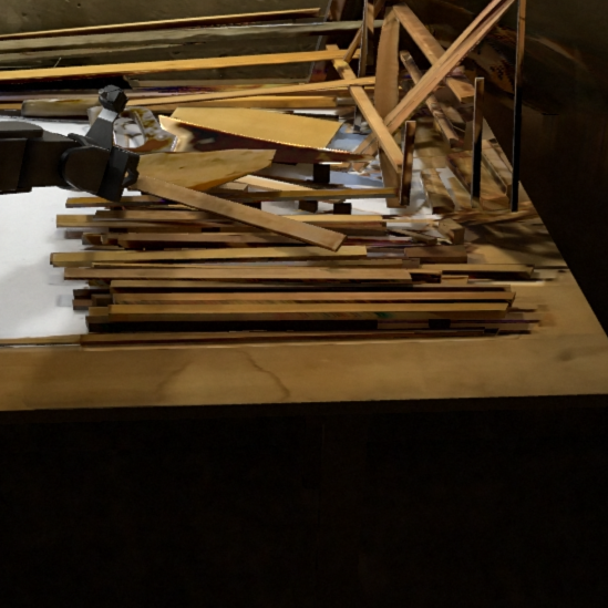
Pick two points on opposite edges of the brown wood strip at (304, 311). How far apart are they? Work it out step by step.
True span ~ 46.3 cm
Edges: (108, 313), (508, 310)
Span in the image = sqrt((508 - 108)**2 + (313 - 310)**2) = 400 px
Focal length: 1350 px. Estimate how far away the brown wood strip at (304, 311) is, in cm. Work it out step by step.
Depth = focal length * true span / span in the image = 1350 * 46.3 / 400 = 156.3 cm
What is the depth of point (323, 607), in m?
1.70
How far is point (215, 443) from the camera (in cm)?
257.6
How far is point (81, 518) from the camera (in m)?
2.40
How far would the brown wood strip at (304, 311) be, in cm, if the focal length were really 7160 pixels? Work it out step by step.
Depth = focal length * true span / span in the image = 7160 * 46.3 / 400 = 828.8 cm
